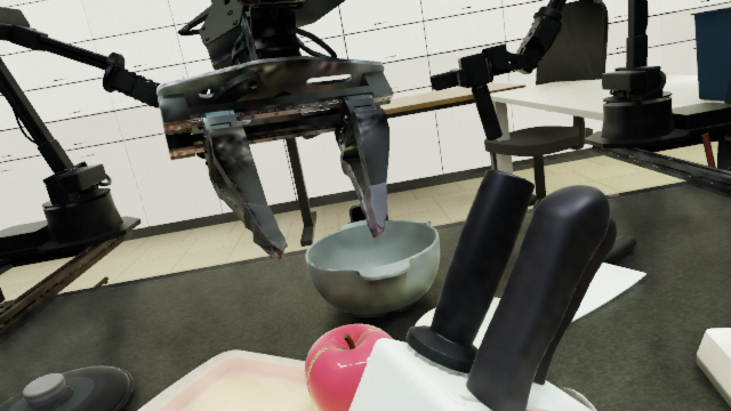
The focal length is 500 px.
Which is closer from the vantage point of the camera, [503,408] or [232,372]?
[503,408]

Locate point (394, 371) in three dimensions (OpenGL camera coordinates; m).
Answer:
(0.008, -0.044, -0.131)

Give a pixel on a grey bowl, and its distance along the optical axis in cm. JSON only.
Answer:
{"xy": [359, 258], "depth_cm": 52.3}

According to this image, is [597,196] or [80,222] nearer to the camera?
[597,196]

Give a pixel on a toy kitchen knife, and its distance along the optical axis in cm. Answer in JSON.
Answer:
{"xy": [557, 246], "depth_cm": 11.3}

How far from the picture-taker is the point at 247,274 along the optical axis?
1.959 feet

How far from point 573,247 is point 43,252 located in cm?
86.1

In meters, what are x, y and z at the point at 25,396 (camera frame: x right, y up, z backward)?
(-0.245, -0.138, -0.359)

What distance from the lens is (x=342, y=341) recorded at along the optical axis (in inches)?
11.74

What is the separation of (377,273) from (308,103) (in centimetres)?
14.7

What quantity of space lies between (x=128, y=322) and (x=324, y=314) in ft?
0.720

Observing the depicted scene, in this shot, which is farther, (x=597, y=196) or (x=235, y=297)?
(x=235, y=297)

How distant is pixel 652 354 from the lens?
0.329 metres

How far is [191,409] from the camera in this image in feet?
1.157

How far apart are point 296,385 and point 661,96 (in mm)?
740

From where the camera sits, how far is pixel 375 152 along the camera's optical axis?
30.7cm

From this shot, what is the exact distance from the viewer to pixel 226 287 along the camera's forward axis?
570 mm

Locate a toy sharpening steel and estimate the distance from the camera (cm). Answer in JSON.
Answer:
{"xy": [449, 344], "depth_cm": 13.6}

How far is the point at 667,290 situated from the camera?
40.2 centimetres

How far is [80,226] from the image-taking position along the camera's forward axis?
2.591 feet
